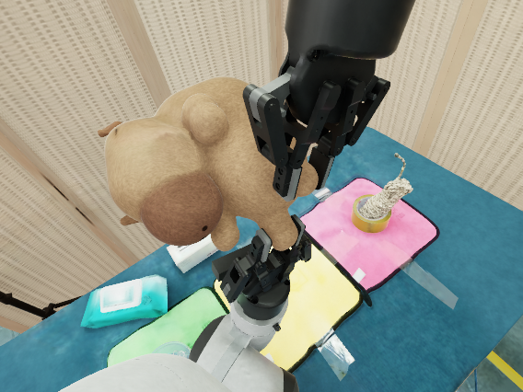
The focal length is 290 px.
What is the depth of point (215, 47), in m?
1.012
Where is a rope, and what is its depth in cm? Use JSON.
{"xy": [399, 187], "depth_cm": 70.9}
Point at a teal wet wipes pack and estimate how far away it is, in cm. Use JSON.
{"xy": [120, 295], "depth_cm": 73.2}
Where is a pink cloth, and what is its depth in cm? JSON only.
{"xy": [408, 224], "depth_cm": 80.5}
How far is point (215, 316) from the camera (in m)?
0.708
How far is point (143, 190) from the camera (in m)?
0.243
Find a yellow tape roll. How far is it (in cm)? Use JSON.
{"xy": [358, 218], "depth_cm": 78.2}
